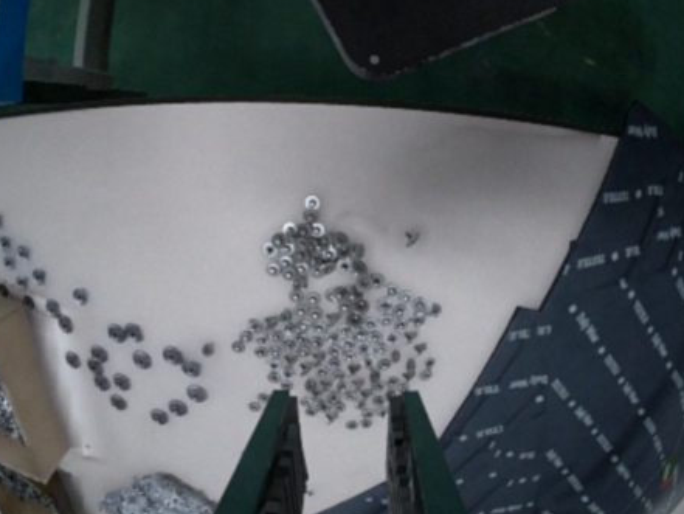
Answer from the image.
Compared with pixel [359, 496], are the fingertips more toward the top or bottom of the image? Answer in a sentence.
The fingertips are closer to the top edge than pixel [359, 496].

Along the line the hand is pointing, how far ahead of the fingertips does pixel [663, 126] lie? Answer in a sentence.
The remaining forward travel before the fingers are even with pixel [663, 126] is 12.2 cm.

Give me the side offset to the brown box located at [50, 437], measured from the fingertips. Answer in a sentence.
The side offset from the fingertips to the brown box located at [50, 437] works out to 24.6 cm to the left.

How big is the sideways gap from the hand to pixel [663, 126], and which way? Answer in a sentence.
Compared with the fingertips, pixel [663, 126] sits off to the side by 20.1 cm to the right.

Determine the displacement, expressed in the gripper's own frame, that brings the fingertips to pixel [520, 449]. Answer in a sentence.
In the end effector's own frame, reaching pixel [520, 449] takes a move of 12.3 cm to the right, 13.2 cm down and 13.5 cm forward.

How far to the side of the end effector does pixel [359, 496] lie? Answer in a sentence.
The arm's lateral step to align the jaws with pixel [359, 496] is 0.5 cm to the right.

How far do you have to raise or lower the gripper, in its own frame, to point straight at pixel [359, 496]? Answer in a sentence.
The up/down move of the end effector in its own frame that lines it up with pixel [359, 496] is 18.0 cm down.

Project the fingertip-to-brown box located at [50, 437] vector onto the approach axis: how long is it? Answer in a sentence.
The fingertips would come level with the brown box located at [50, 437] after a forward move of 11.6 cm.

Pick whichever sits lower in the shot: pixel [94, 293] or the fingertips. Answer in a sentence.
In the shot, the fingertips appear lower than pixel [94, 293].

